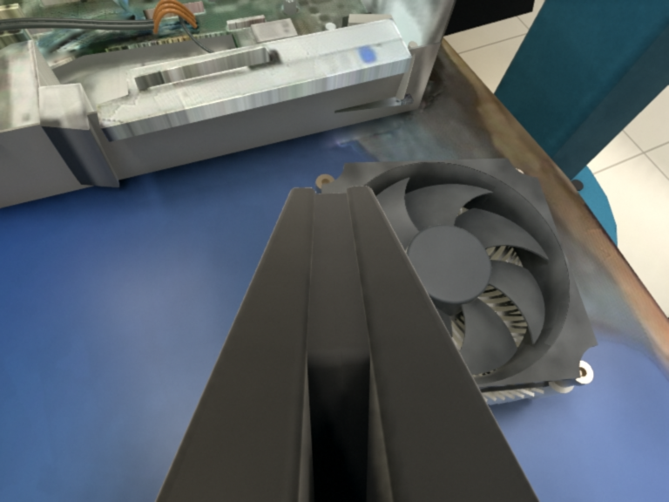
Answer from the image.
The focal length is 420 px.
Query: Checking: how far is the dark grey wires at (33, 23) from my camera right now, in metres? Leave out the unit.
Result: 0.18
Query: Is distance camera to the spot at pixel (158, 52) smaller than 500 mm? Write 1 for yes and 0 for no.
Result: 1
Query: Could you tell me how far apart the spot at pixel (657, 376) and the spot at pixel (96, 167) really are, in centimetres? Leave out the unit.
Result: 24
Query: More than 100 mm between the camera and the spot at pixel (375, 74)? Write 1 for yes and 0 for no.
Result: 1
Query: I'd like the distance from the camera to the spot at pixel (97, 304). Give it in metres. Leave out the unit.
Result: 0.17
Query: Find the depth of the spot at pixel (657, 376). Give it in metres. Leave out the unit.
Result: 0.17
